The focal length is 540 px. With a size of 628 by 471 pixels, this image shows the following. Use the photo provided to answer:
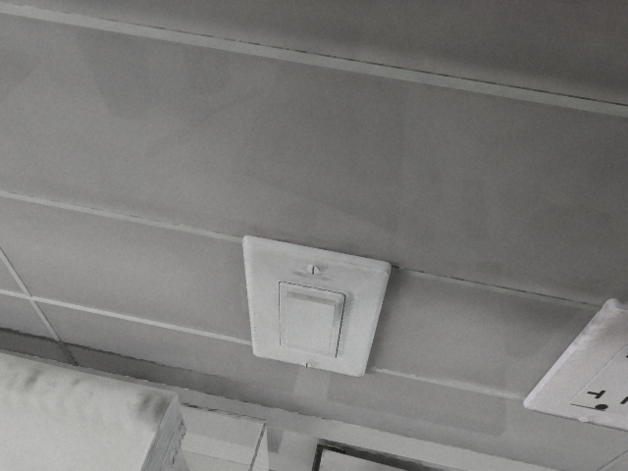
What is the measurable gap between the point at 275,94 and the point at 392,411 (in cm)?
26.0

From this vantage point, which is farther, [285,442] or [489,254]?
[285,442]

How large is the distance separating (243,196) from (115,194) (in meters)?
0.064

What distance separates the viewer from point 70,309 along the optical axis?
0.353 metres

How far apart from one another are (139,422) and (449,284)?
7.78 inches

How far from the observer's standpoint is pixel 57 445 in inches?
12.02

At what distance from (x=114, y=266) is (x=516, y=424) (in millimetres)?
270

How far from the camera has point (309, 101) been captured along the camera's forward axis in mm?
189

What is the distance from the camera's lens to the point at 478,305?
0.259 metres

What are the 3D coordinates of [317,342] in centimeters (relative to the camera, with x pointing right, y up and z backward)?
(0.2, -6.0, -29.7)

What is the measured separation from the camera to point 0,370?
33.3 centimetres

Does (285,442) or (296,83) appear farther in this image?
(285,442)

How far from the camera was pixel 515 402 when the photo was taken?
1.069 ft

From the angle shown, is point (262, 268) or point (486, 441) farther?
point (486, 441)

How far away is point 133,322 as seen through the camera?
349 millimetres

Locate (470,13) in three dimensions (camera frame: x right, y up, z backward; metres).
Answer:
(0.045, 0.064, -0.153)

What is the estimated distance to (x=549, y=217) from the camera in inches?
8.11
